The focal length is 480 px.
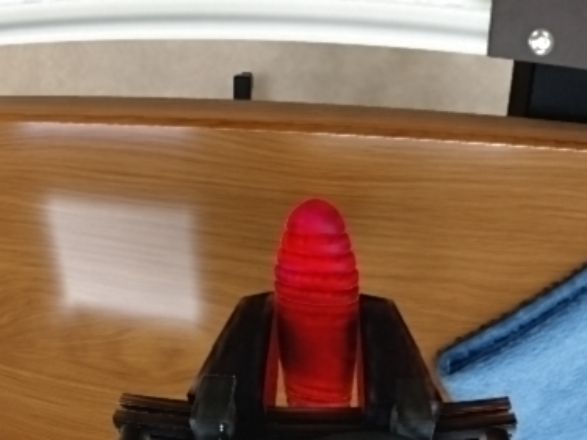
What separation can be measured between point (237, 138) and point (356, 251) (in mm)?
68

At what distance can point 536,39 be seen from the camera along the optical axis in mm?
131

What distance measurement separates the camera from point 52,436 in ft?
0.954

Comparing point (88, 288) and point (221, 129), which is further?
point (88, 288)

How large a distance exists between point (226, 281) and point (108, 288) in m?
0.062

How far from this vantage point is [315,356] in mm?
136

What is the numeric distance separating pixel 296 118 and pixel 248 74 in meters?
0.602

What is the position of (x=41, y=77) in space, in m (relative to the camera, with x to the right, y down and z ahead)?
(-0.506, -0.267, 0.830)

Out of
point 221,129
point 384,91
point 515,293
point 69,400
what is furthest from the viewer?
point 384,91

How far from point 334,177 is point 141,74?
28.86 inches

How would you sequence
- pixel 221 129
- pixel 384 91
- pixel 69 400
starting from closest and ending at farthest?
pixel 221 129
pixel 69 400
pixel 384 91

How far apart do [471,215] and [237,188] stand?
98 millimetres

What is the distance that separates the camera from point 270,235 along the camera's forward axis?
20.2cm

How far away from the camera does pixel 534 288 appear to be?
20.4 centimetres

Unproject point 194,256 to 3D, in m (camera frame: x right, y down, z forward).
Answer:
(-0.044, 0.016, 0.210)

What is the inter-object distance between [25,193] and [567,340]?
0.265 metres

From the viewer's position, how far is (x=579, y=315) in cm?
19.2

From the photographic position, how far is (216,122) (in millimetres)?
183

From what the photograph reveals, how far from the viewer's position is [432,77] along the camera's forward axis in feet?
2.528

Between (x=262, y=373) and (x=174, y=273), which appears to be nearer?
(x=262, y=373)

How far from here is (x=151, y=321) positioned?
9.03 inches

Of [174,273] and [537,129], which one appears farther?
[174,273]

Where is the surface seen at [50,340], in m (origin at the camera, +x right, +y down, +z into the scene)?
(-0.139, 0.072, 0.246)
